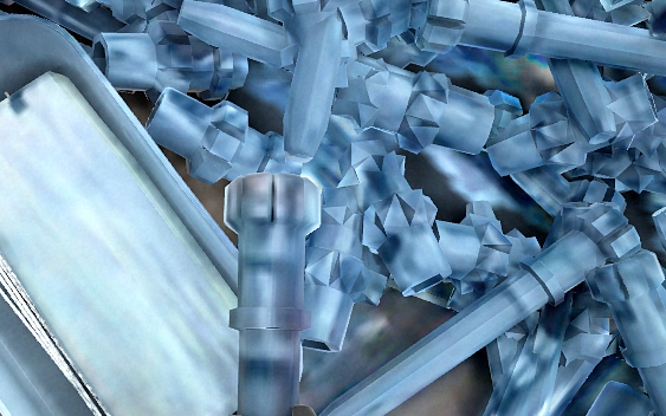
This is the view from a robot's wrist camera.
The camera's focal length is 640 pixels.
Now determine: point (627,63) or the blue-grey stem near (263,280), which is farther from the camera? Answer in JSON.
=> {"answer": "point (627,63)"}
How distant is point (163,228) from the blue-grey stem near (263,280), in cm? Answer in JSON.
=> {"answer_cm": 6.7}
What's the distance from my viewpoint to point (163,228), in cm? Answer in JSON.
=> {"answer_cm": 16.8}
the depth at point (56,280), in cm? Answer in JSON.
=> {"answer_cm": 16.0}
